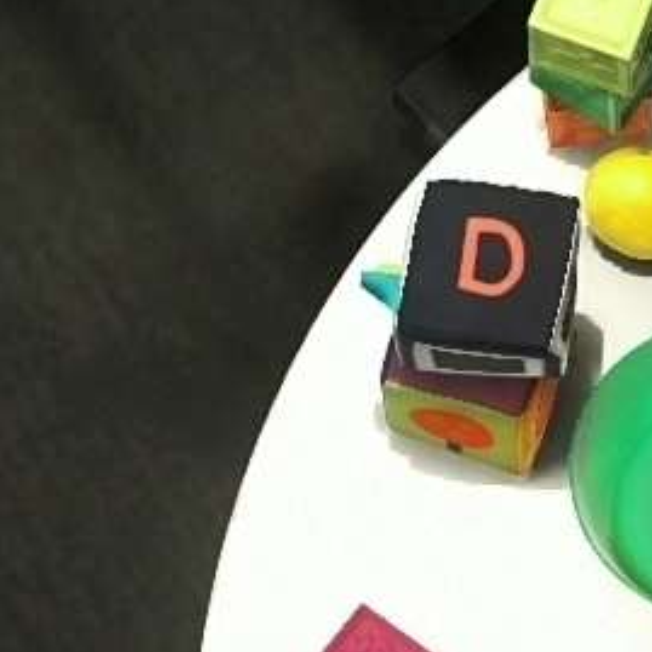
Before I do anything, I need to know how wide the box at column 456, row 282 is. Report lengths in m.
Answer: 0.10
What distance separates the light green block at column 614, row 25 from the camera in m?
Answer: 2.75
